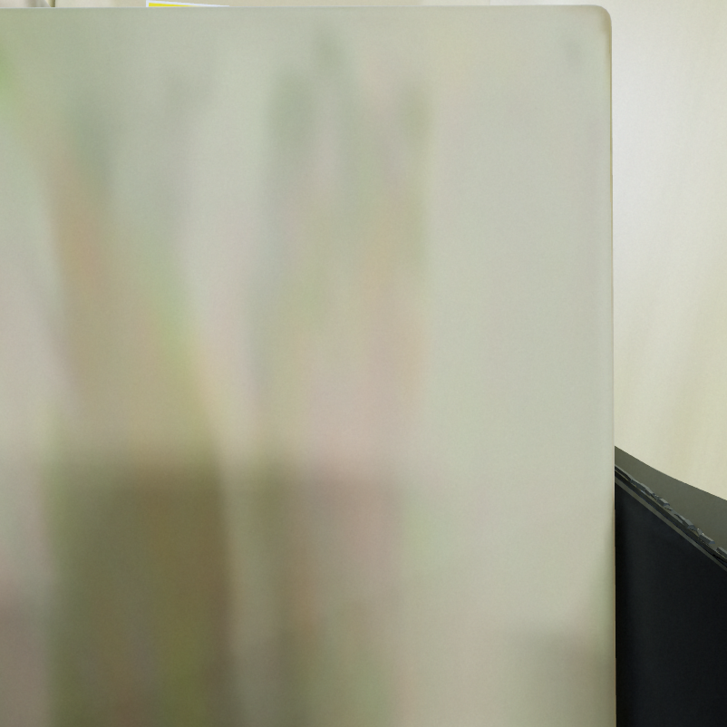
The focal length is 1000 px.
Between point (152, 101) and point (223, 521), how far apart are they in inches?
1.84

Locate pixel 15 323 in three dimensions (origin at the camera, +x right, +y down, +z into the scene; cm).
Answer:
(-3.8, -0.4, 10.9)

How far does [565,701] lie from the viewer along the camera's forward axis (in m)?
0.111

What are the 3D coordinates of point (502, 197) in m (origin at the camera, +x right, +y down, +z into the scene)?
(0.015, -0.018, 0.110)

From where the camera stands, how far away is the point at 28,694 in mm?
109

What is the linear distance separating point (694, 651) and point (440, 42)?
6.7 centimetres

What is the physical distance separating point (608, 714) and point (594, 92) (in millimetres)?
68

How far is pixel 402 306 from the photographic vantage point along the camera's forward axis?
0.360 feet

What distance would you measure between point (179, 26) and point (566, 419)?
60 millimetres

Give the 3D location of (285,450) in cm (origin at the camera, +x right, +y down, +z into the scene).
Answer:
(-0.8, 0.9, 10.9)

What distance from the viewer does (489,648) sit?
110mm

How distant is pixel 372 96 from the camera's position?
11.0 centimetres

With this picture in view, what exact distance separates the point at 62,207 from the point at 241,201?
2.0cm

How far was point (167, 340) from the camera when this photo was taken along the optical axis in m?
0.109

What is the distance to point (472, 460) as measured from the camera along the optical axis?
11.0 centimetres

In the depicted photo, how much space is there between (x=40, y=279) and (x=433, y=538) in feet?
0.169

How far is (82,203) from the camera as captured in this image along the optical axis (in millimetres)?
109

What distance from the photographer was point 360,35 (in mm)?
109
